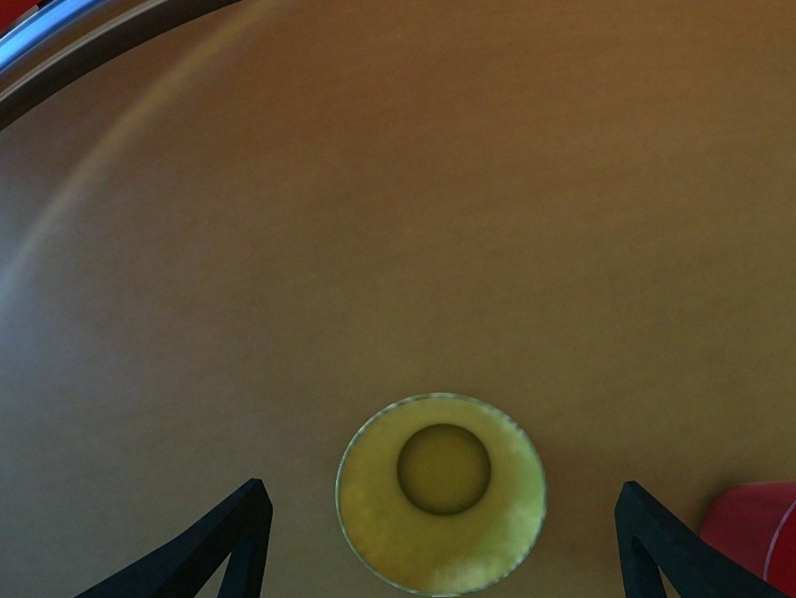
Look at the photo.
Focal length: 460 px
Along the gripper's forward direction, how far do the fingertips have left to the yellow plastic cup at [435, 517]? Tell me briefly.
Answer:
Approx. 67 mm.
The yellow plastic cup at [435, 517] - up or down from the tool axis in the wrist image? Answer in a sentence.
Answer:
Head down to aim at the yellow plastic cup at [435, 517].
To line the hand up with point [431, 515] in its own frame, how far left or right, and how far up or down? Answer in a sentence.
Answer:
Aligning the claw with point [431, 515] in the gripper's own frame takes 9 mm left and 100 mm down.
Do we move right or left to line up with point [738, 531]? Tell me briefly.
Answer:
Point [738, 531]? right.
